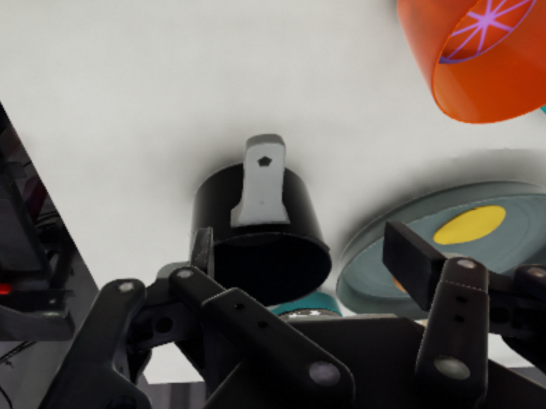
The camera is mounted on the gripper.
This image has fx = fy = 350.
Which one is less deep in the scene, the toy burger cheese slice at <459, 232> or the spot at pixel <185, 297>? spot at pixel <185, 297>
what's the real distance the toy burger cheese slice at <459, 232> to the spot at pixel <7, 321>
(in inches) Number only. 23.6
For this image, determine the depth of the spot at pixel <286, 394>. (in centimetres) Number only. 7.5
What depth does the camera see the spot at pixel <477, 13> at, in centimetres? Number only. 18.0
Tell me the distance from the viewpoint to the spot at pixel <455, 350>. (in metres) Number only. 0.082
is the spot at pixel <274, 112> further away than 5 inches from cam Yep.
